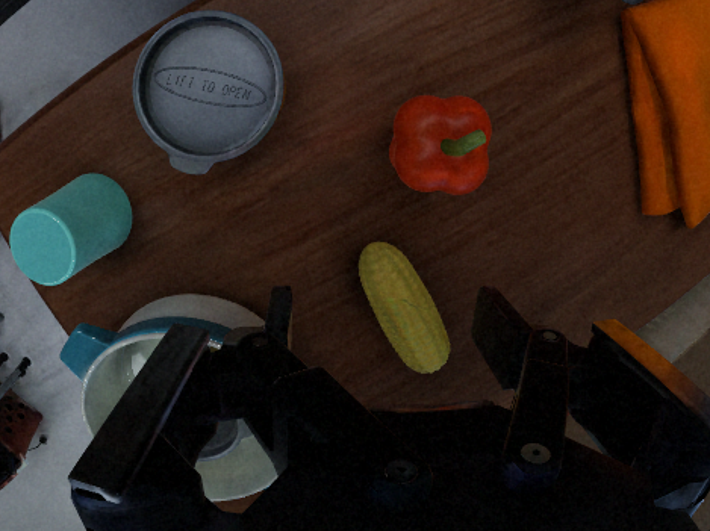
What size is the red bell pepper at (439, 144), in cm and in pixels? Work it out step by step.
Actual size ≈ 4.1 cm
Edges: (436, 190), (444, 98)
Apparent size = √((444 - 436)² + (190 - 98)²) = 92 px
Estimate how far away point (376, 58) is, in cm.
23.3
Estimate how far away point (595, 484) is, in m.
0.063
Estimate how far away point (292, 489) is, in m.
0.070
